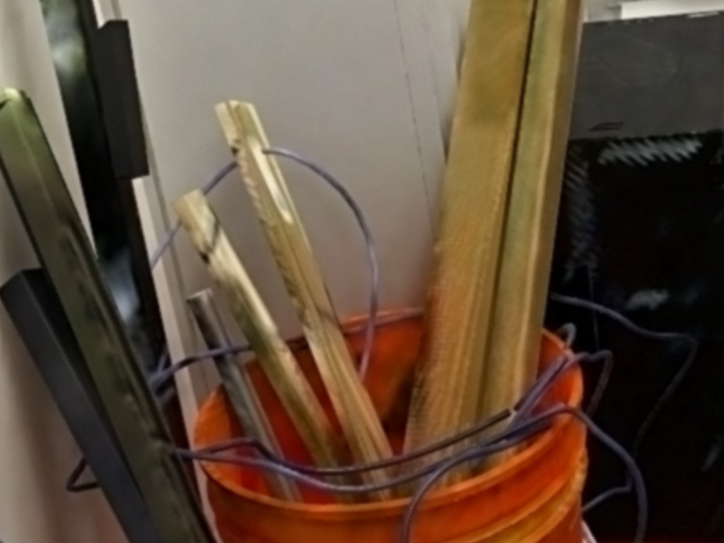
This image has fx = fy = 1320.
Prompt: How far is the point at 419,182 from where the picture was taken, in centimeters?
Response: Approx. 117.5 centimeters.

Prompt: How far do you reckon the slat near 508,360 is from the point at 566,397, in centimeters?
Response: Approx. 5.5 centimeters.

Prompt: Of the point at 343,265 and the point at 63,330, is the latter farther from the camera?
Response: No.

